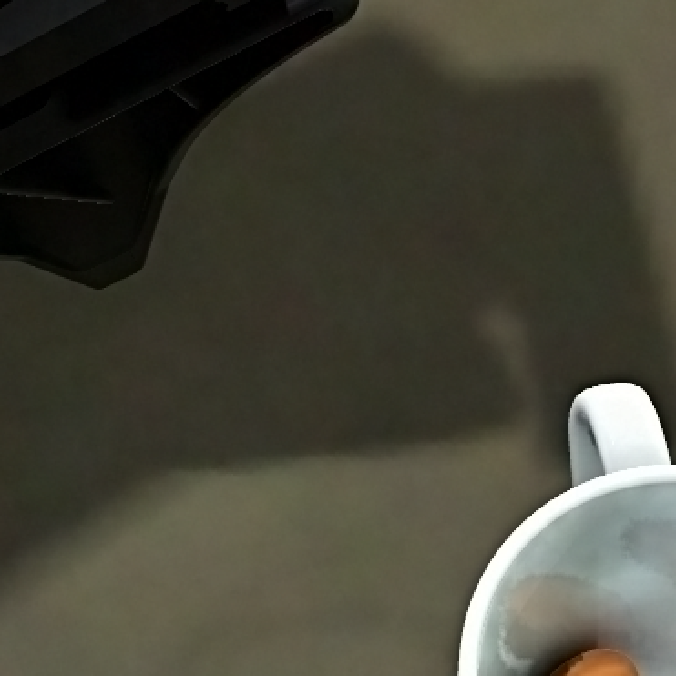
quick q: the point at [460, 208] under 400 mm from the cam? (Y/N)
N.
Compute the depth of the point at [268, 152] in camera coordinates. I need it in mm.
569
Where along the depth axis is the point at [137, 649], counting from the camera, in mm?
502
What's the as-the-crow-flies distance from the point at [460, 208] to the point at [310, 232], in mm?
36
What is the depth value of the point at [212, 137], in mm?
569
